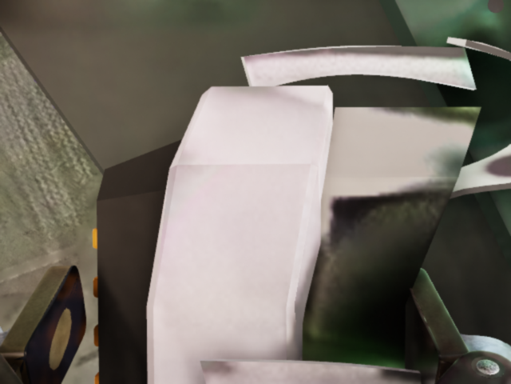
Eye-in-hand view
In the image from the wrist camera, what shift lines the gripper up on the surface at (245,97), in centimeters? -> About 0.2 centimetres to the right and 5.0 centimetres up.
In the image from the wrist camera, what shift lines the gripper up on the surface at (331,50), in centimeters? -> About 2.7 centimetres to the right and 5.9 centimetres up.
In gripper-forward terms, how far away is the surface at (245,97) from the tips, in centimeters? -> Approximately 0.6 centimetres.
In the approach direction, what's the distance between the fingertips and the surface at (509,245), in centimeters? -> Roughly 3.7 centimetres.
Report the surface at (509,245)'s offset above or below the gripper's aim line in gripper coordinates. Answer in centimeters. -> The TCP, moving up or down in gripper coordinates to center on the surface at (509,245), needs to go 1.1 centimetres down.
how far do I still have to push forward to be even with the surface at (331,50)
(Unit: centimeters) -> Close to 2.4 centimetres.
